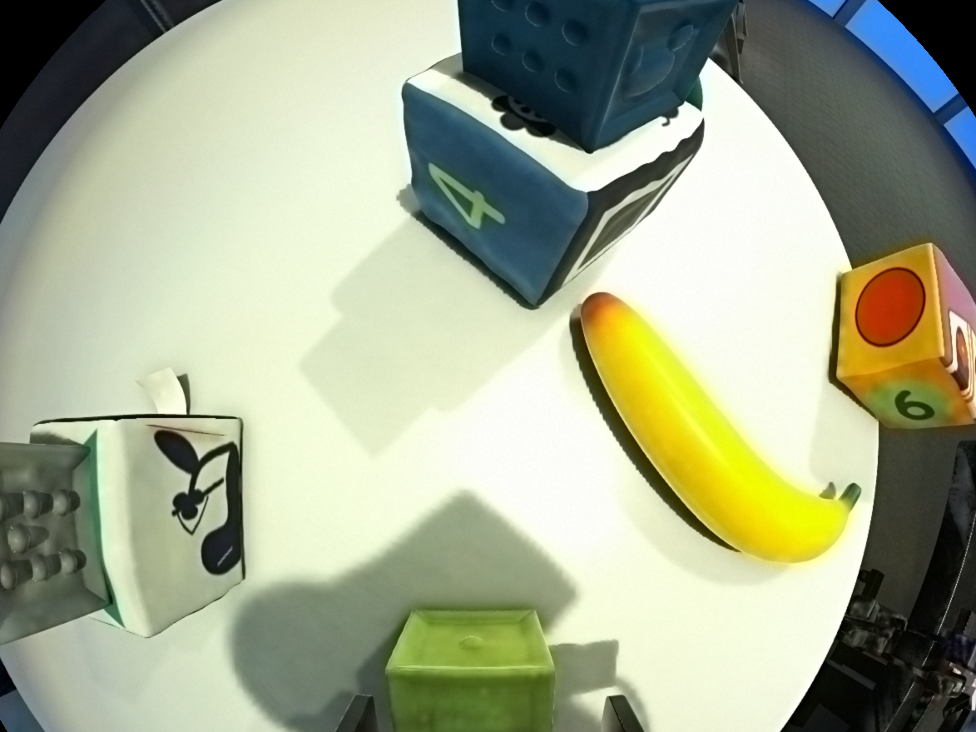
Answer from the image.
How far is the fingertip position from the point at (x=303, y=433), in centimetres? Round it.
14 centimetres
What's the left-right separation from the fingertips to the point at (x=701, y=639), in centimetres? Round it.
right 11 centimetres
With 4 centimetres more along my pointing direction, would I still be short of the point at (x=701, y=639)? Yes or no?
no
